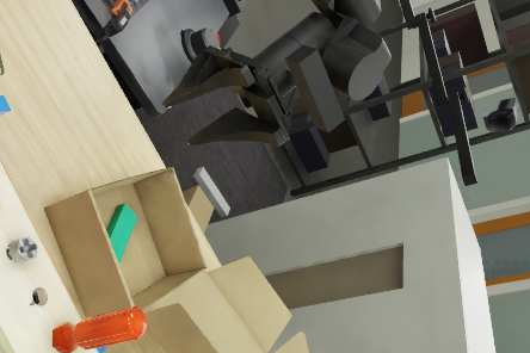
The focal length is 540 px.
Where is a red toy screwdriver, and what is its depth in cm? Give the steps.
Location: (96, 327)
Endpoints: (95, 315), (102, 346)
Apparent size = √((102 − 95)² + (346 − 315)²) = 32 px
True size ≈ 2.5 cm
Depth = focal length × true size ÷ apparent size = 540 × 2.5 ÷ 32 = 42.2 cm
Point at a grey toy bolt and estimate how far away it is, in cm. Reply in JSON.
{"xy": [25, 252], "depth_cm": 42.4}
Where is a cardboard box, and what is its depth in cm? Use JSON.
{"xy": [219, 324], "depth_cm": 70.4}
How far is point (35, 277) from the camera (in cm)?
43.2
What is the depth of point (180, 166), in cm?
233.4
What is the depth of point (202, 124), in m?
2.586
